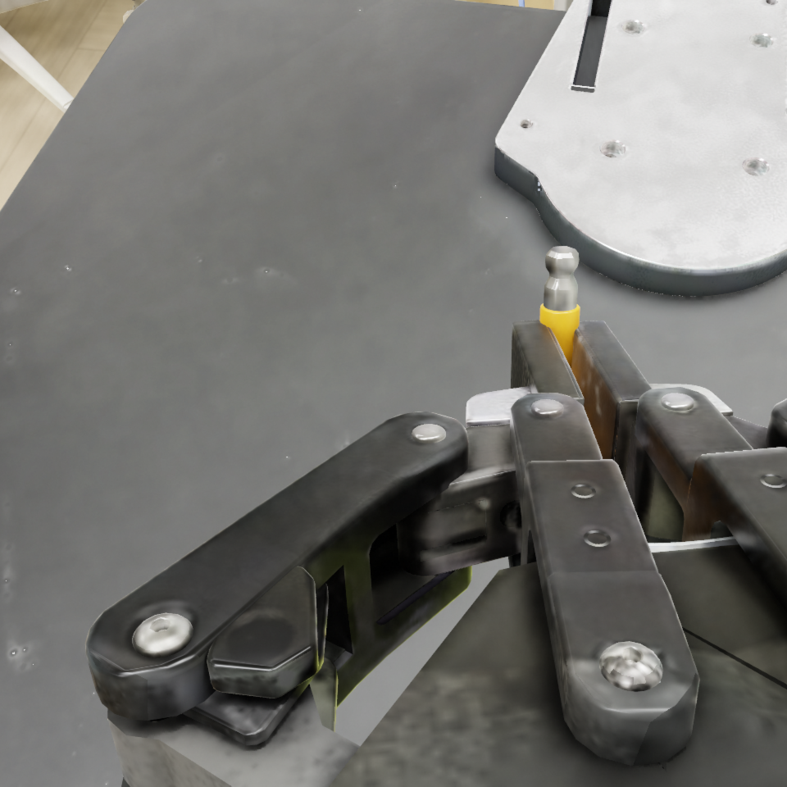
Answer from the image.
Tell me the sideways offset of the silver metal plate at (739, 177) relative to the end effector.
right: 0.137 meters
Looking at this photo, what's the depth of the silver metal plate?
0.404 meters
